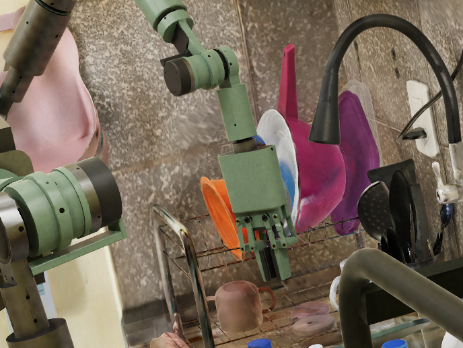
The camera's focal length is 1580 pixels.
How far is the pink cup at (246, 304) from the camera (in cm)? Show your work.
Actual size: about 10.9 cm
Edges: (216, 310), (275, 299)
Apparent size = sqrt((275 - 216)^2 + (310 - 299)^2) = 60 px
Depth = focal length * actual size / apparent size = 1580 * 10.9 / 60 = 287.0 cm
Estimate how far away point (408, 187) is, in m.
2.579
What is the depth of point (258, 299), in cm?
284.0
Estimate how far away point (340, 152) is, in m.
2.752
